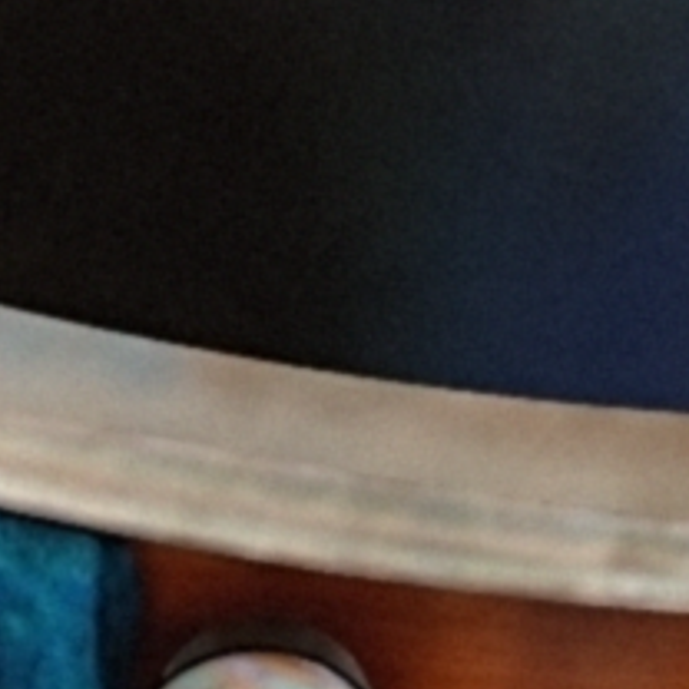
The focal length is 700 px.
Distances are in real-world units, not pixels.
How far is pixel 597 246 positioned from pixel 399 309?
0.071 ft

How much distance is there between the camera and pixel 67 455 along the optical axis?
0.201ft

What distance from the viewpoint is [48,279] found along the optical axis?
0.06 m

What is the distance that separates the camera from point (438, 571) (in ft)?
0.20

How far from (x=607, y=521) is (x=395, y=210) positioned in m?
0.04

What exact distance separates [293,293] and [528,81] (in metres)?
0.04

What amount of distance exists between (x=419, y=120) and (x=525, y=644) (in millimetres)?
77

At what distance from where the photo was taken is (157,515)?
0.06 metres

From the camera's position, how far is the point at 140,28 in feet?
0.22

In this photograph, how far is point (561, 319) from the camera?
0.06 m

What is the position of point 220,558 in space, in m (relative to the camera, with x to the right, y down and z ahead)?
(-0.018, 0.031, 0.097)

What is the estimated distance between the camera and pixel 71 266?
61mm

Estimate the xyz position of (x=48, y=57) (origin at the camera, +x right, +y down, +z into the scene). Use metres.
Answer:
(-0.031, -0.031, 0.066)

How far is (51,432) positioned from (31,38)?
0.04 metres

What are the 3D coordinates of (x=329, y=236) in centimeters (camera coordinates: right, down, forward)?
(-0.1, -1.0, 6.4)

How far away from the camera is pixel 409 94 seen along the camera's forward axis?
0.07 metres

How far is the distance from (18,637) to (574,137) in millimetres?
94

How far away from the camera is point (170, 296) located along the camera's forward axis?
0.202 feet
